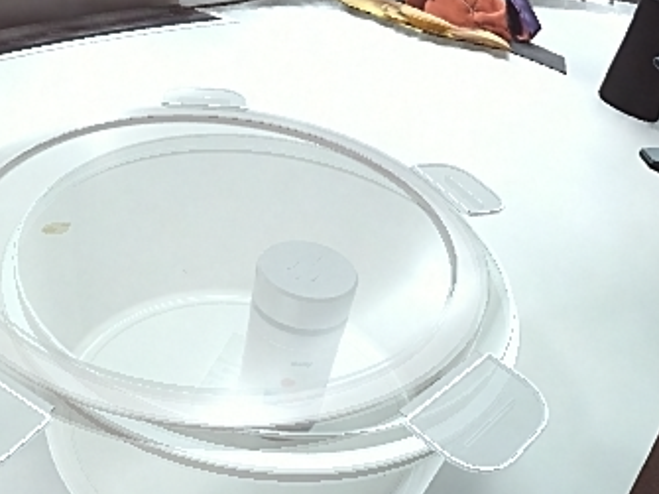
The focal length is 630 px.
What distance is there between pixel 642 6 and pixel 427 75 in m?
0.313

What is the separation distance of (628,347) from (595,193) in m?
0.200

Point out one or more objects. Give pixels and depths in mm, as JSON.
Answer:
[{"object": "purple packet", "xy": [522, 34], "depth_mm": 916}, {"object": "dark flask", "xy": [650, 20], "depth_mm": 684}]

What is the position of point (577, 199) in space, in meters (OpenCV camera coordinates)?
(0.190, -0.039, 0.463)

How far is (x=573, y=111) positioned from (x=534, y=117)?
0.095 m

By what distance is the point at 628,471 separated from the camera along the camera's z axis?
0.240 m

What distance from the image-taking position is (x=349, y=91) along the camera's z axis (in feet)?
1.824

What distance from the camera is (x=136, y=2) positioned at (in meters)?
0.700

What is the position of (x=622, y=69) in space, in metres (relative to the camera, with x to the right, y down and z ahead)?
(0.371, -0.226, 0.725)

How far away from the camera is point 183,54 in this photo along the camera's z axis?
1.878ft

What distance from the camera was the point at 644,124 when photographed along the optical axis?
2.365 ft

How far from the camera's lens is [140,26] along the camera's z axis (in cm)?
63.8

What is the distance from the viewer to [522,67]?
2.615 feet

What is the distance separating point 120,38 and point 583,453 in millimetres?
555

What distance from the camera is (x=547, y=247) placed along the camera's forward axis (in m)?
0.387
